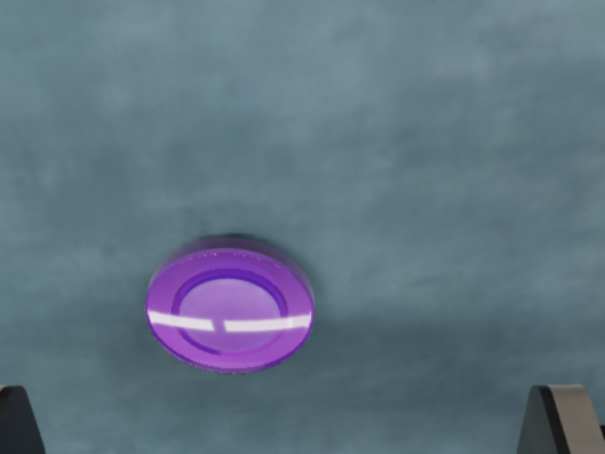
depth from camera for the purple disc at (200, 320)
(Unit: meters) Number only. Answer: 0.144
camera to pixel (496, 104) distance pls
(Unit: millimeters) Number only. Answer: 124
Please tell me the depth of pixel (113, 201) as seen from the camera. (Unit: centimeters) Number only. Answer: 13.6
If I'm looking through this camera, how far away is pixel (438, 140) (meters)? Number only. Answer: 0.128
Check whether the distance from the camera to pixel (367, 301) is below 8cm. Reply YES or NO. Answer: NO
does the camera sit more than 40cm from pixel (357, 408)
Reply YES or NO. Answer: NO
